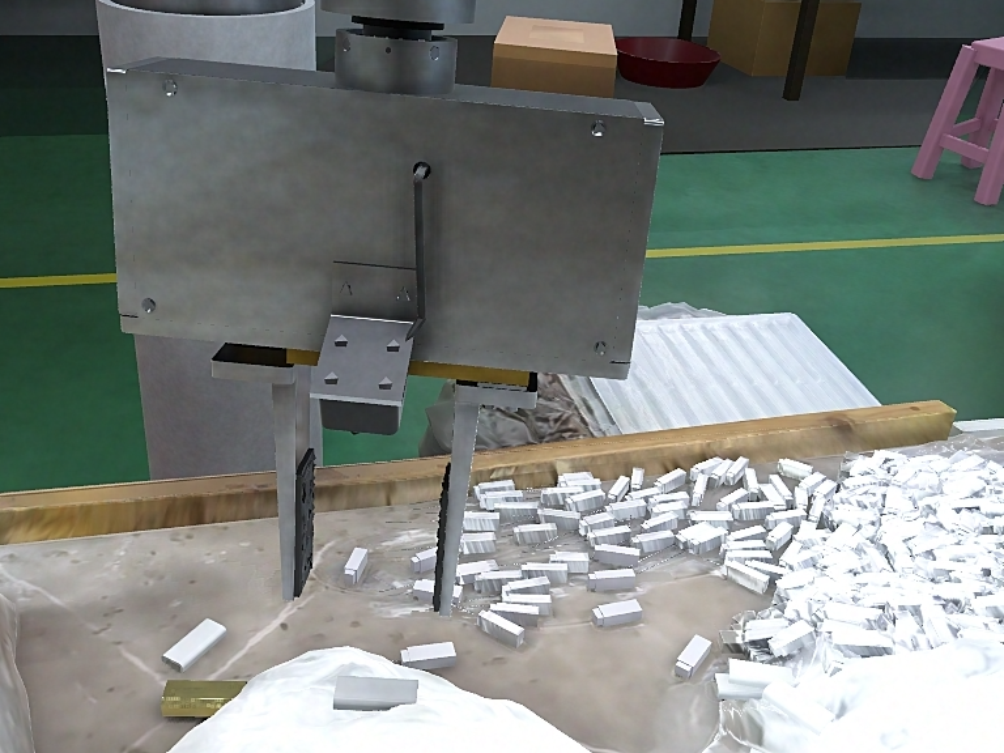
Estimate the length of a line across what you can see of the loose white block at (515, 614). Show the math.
True size ≈ 2.6 cm
Endpoints: (490, 611), (538, 617)
Size in the image = √((538 - 490)² + (617 - 611)²) = 48 px
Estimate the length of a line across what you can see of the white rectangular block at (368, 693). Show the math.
True size ≈ 3.1 cm
Endpoints: (334, 692), (416, 696)
Size in the image = √((416 - 334)² + (696 - 692)²) = 82 px
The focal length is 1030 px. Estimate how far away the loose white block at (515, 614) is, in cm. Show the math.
Depth = focal length · true size / size in the image = 1030 · 2.6 / 48 = 55.8 cm
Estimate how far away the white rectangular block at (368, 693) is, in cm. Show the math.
Depth = focal length · true size / size in the image = 1030 · 3.1 / 82 = 38.9 cm
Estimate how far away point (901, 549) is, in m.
0.584
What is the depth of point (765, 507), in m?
0.654
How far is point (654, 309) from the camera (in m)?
1.385
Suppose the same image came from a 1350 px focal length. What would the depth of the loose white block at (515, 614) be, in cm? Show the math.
Depth = focal length · true size / size in the image = 1350 · 2.6 / 48 = 73.1 cm
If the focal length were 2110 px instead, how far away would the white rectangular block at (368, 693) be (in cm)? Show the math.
Depth = focal length · true size / size in the image = 2110 · 3.1 / 82 = 79.8 cm
